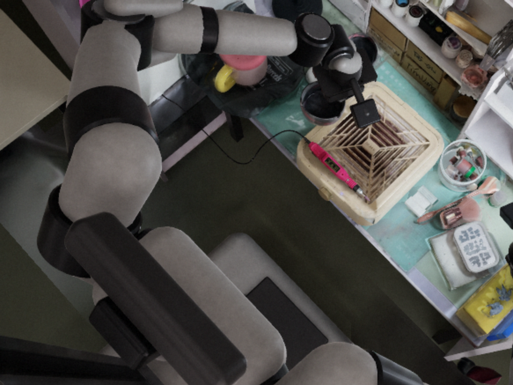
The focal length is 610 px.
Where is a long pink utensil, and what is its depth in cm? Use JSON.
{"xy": [489, 182], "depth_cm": 123.7}
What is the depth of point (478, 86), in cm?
118.0
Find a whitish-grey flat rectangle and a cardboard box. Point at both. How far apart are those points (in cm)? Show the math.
Whitish-grey flat rectangle: pixel (457, 270), depth ≈ 119.3 cm
Cardboard box: pixel (381, 24), depth ≈ 126.2 cm
Offset in the image plane ≈ 52.1 cm
Depth offset = 126.2 − 119.3 = 6.9 cm
Total distance = √(offset in the image plane² + depth offset²) = √(52.1² + 6.9²) = 52.6 cm
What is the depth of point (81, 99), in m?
0.606
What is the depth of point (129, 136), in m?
0.575
